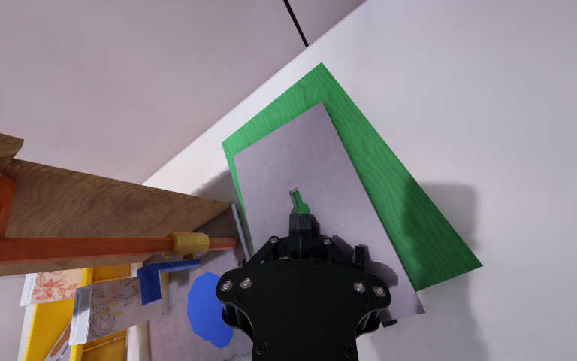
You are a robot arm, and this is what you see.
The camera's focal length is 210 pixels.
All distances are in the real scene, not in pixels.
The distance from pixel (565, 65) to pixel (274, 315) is 12.4 inches.
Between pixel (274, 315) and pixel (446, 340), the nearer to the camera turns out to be pixel (274, 315).
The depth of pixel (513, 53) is 8.0 inches.
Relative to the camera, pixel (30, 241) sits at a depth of 4.9 inches.
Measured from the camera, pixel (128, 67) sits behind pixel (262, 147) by 2.0 inches.
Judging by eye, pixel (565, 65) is 7.2 inches from the camera.
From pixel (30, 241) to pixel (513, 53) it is 16.5 inches.
